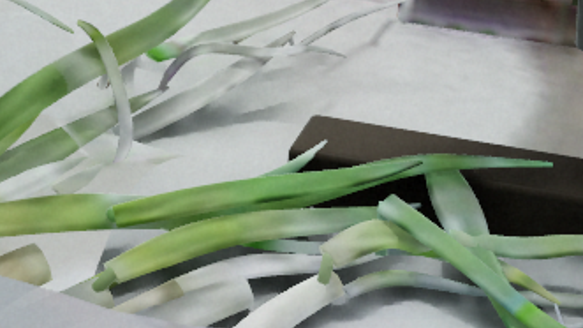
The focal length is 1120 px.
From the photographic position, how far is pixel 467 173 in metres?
0.398

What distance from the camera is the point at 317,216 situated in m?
0.378

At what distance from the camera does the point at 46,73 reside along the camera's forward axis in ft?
1.422

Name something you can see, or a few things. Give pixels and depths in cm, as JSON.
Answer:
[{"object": "long green onion", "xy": [272, 313], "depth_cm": 34.5}]

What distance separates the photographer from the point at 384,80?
0.531 metres

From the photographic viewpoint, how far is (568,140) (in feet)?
1.580

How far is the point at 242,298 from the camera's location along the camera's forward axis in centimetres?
35.6

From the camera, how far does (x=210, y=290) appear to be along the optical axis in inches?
13.97

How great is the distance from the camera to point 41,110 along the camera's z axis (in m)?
0.427

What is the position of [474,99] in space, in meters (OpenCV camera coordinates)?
(0.085, -0.030, 0.515)

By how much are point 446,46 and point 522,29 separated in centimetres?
4.3

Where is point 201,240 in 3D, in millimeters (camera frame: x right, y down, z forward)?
(-28, 24, 362)
